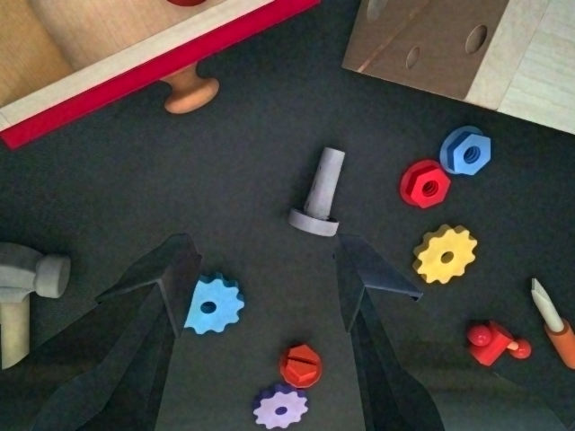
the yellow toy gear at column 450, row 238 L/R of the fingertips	Right
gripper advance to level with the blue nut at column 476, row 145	14 centimetres
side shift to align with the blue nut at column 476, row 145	Right by 14 centimetres
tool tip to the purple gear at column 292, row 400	27 centimetres
